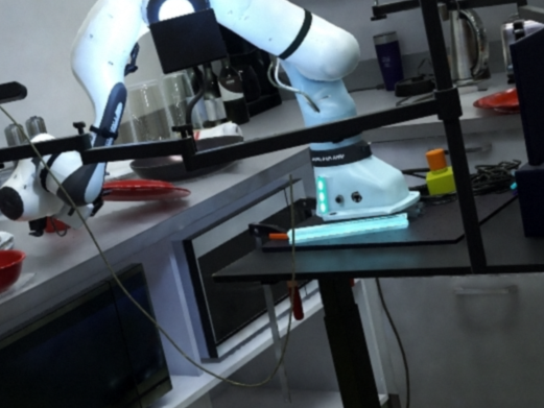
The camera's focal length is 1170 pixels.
nearest to cam (the red plate at (166,192)|the dark blue flask at (385,44)): The red plate.
3D distance between the red plate at (166,192) and the spot at pixel (367,109): 0.94 m.
larger camera distance the spot at pixel (367,109) or the spot at pixel (242,191): The spot at pixel (367,109).
distance camera to the spot at pixel (338,39): 2.29 m.
spatial distance the spot at pixel (30,346) to the spot at pixel (338,39): 0.86 m.
the spot at pixel (252,183)/the spot at pixel (370,127) closer to camera: The spot at pixel (370,127).
